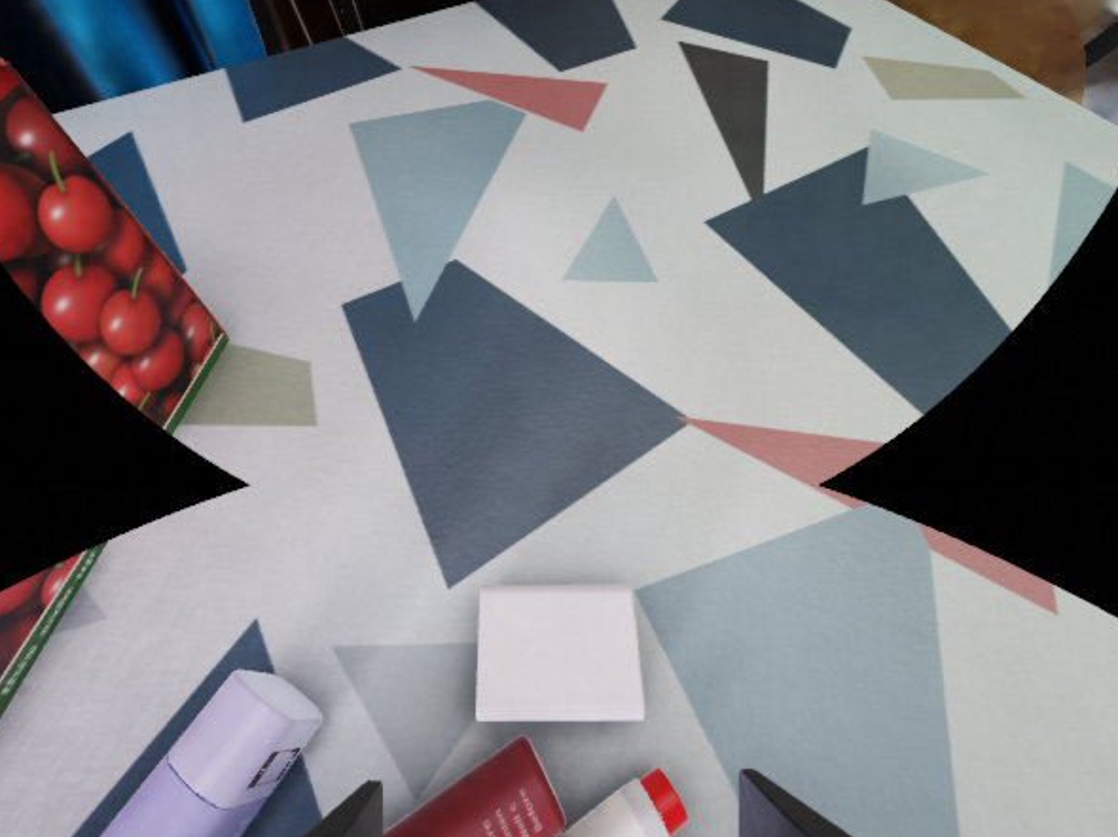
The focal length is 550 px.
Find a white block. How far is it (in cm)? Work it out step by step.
Pixel: (575, 625)
Endpoints: (477, 653), (638, 653)
Apparent size = 638 - 477 = 161 px
Actual size ≈ 4.4 cm
Distance = focal length · actual size / apparent size = 550 · 4.4 / 161 = 15.0 cm
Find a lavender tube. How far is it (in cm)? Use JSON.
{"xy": [243, 743], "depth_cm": 13.0}
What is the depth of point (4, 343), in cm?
1.4
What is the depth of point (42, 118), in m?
0.147
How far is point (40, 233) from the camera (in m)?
0.151
